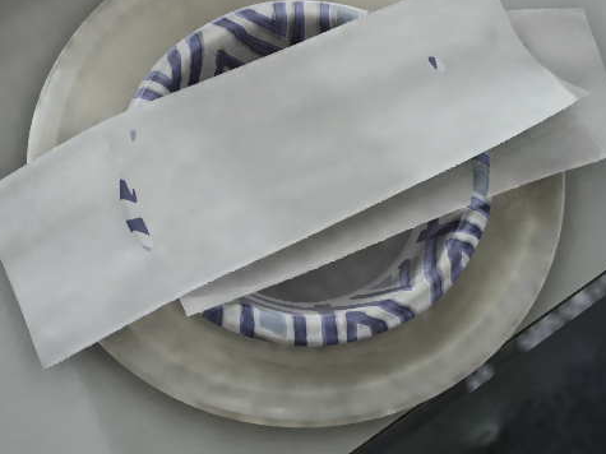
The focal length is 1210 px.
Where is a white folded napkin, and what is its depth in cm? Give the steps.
Position in the image: (225, 134)
Edge pixels: (9, 278), (512, 27)
Span in the image = √((512 - 9)² + (278 - 27)²) = 562 px
Actual span ≈ 23.0 cm
Depth = focal length × actual span / span in the image = 1210 × 23.0 / 562 = 49.5 cm
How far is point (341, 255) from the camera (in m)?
0.47
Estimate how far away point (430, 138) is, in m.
0.48
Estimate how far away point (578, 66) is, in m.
0.52
